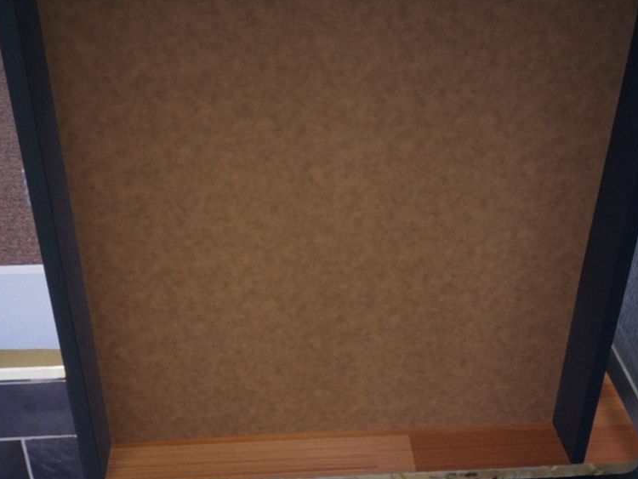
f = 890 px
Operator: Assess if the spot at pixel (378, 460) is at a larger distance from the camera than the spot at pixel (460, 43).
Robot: yes
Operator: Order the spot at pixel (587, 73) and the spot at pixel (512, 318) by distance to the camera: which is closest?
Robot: spot at pixel (587, 73)
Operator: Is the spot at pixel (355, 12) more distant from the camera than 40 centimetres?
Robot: yes
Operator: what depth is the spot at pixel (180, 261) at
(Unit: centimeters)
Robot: 55.0
